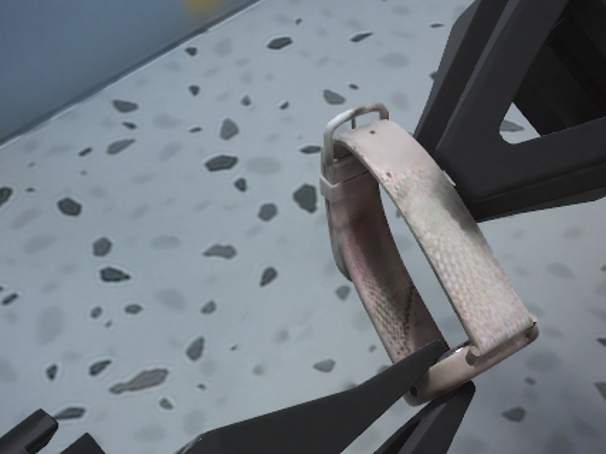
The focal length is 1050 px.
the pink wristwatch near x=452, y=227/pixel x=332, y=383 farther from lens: Pixel x=332, y=383.
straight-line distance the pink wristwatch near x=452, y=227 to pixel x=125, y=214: 410 mm.
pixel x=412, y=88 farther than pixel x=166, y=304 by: 122 mm.
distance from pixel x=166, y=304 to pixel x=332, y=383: 109 mm.
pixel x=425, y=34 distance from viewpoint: 741 mm.
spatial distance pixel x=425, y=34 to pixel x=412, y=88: 64 mm.
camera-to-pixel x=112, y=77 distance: 729 mm.
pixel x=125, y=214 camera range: 630 mm.
